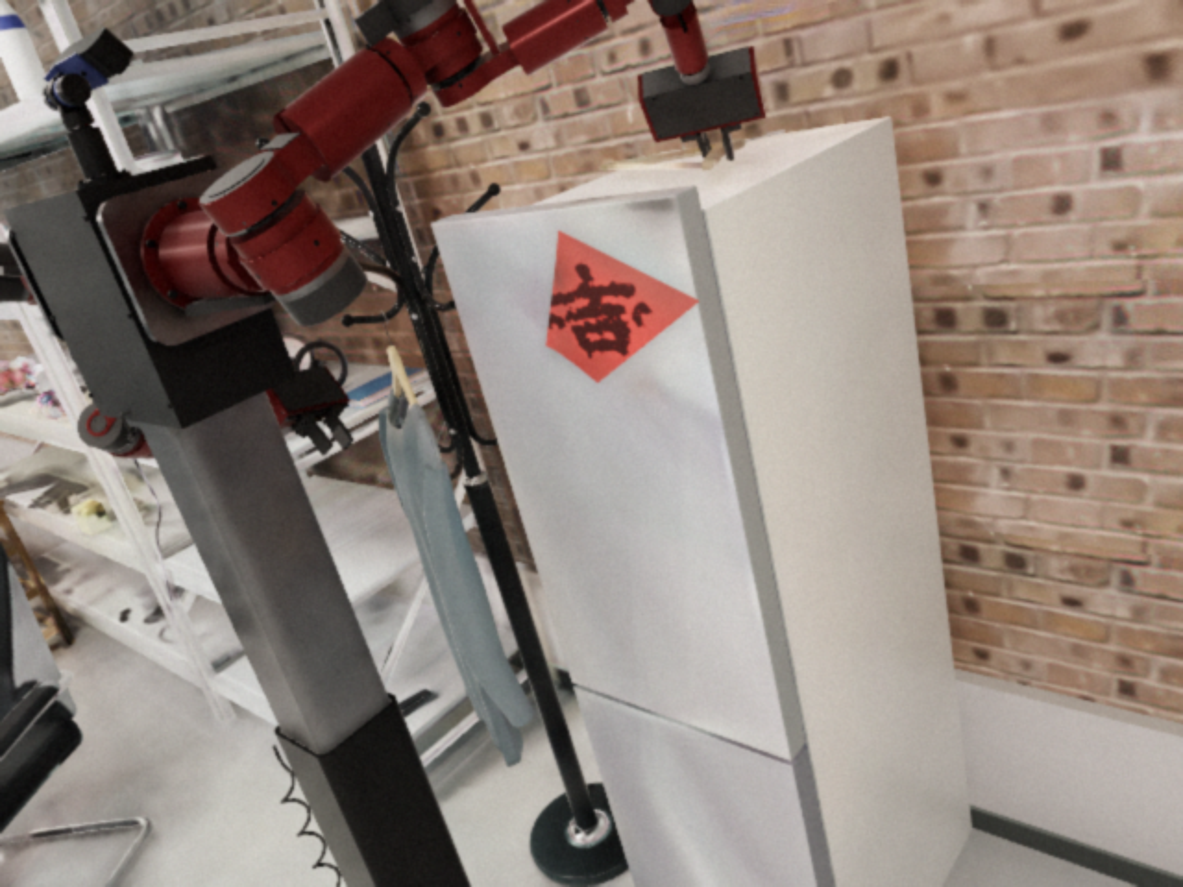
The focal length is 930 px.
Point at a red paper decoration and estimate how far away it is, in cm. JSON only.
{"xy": [616, 300], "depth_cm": 118.3}
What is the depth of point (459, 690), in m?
2.619
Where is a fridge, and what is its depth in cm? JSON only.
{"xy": [703, 597], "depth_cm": 133.5}
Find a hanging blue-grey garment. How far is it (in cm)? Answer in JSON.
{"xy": [500, 699], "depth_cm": 166.1}
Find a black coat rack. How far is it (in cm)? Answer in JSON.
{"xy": [562, 830], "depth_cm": 225.0}
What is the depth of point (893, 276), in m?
1.479
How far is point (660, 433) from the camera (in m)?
1.242
